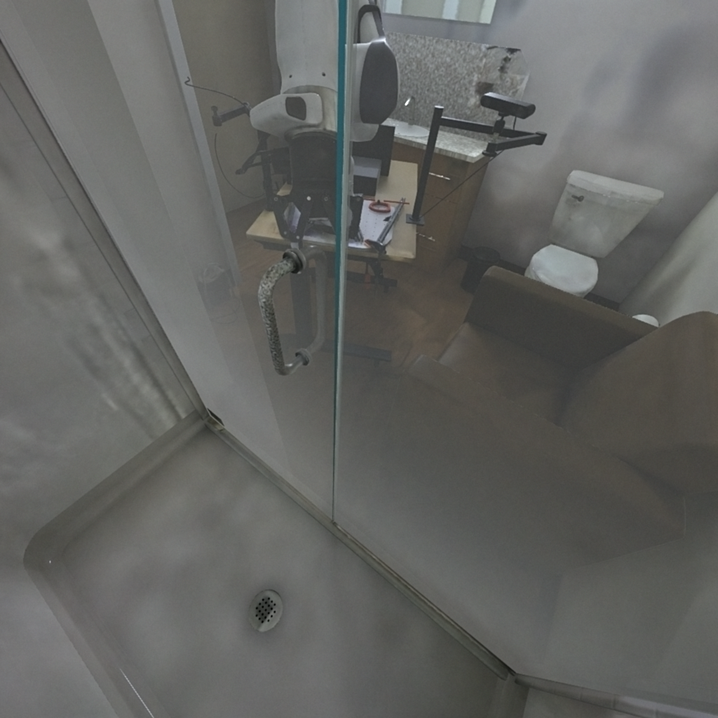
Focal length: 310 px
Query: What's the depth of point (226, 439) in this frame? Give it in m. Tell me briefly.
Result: Around 1.450 m.
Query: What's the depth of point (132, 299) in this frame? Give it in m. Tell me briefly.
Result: Around 0.957 m.
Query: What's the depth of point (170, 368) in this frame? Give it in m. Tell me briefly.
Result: Around 1.208 m.
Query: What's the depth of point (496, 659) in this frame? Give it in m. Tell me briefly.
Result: Around 1.007 m.
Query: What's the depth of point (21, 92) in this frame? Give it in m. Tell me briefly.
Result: Around 0.602 m.
